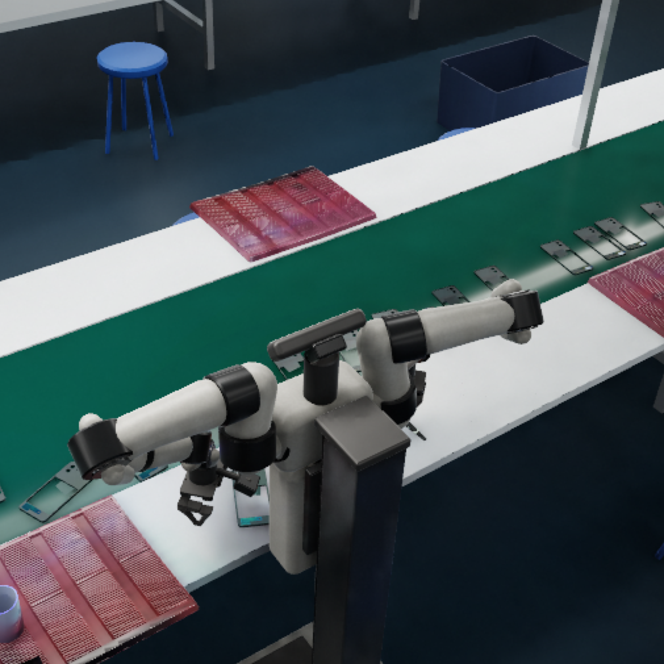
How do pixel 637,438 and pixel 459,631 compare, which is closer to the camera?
pixel 459,631
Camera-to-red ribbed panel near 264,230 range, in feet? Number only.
9.6
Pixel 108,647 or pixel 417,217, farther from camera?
pixel 417,217
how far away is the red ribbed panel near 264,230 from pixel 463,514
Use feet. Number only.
3.5
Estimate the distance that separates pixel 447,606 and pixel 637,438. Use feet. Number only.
3.2
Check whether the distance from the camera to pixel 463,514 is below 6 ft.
Nope.
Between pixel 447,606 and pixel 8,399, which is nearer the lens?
pixel 8,399
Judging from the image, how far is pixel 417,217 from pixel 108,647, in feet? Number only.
5.5
